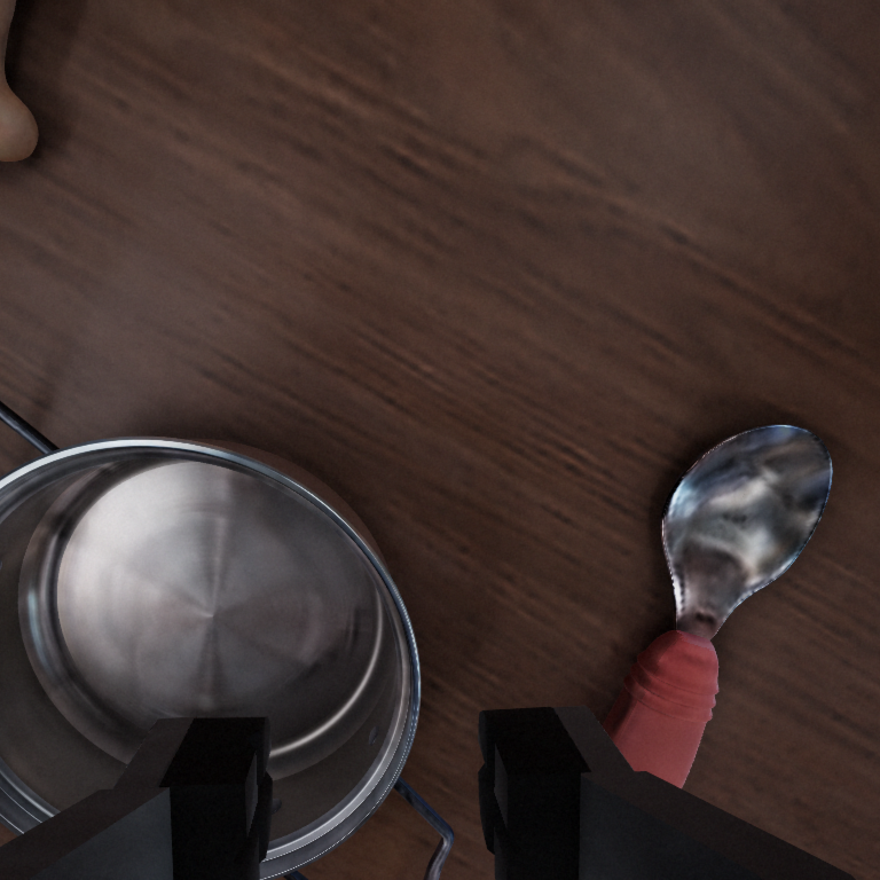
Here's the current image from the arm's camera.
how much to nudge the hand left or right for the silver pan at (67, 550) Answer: It comes to 2.9 inches to the left.
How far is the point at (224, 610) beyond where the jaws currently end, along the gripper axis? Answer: 2.4 inches along the approach axis.
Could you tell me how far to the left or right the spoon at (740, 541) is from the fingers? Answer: Should be 3.3 inches to the right.
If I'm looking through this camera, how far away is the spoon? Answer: Maybe 5.5 inches.
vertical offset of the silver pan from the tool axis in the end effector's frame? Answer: Around 0.5 inches up, I think.
